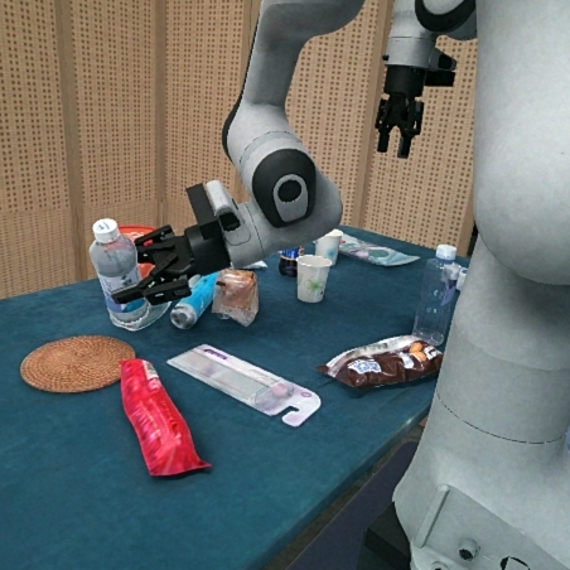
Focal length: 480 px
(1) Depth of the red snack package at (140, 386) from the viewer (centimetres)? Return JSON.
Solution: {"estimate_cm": 62.2}
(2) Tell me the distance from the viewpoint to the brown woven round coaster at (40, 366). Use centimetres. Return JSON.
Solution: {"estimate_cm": 68.7}
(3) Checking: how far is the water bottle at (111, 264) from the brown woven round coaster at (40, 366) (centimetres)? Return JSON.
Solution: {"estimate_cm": 19.8}
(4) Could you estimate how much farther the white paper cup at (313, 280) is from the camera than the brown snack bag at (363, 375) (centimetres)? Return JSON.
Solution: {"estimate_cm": 29.4}
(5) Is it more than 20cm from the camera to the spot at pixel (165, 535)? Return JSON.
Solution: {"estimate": true}
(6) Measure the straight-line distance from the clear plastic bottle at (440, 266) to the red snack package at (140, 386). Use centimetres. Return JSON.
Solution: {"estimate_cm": 51.6}
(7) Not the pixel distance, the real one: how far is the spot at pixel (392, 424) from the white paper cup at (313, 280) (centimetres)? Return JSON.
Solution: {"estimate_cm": 40.2}
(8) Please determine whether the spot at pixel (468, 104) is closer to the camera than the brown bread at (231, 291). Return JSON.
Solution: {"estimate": false}
